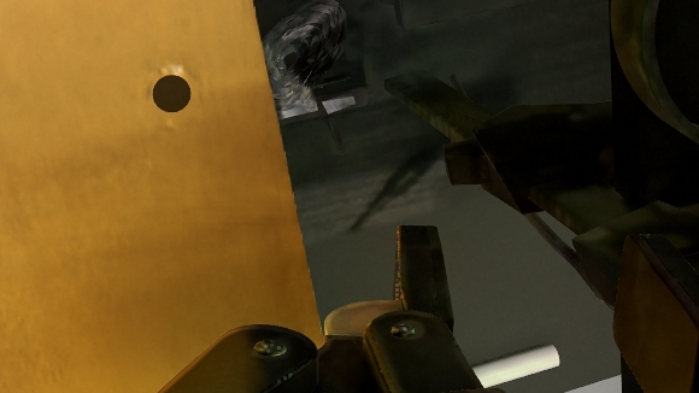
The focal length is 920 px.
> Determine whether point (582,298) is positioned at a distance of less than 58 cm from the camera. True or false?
False.
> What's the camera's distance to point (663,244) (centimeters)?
About 16.2 cm from the camera.
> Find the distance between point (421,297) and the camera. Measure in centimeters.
Close to 14.1 cm.
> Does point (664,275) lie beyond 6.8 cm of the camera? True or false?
True.
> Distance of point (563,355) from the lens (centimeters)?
Around 138.0 cm.
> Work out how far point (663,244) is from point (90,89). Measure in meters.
My estimate is 0.133 m.
